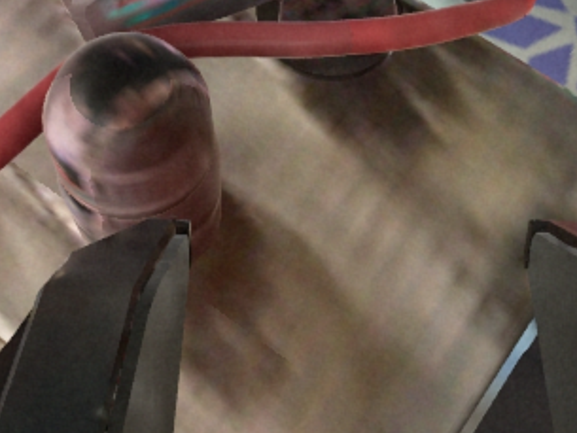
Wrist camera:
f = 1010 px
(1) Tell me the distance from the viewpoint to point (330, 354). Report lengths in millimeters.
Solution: 144mm.
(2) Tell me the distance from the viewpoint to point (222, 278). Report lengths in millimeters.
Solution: 147mm.
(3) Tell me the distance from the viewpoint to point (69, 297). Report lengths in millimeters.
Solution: 75mm.
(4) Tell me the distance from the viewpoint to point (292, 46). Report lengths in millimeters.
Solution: 135mm.
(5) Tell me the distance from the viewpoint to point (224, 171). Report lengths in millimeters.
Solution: 153mm.
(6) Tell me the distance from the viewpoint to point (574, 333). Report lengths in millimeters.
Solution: 91mm.
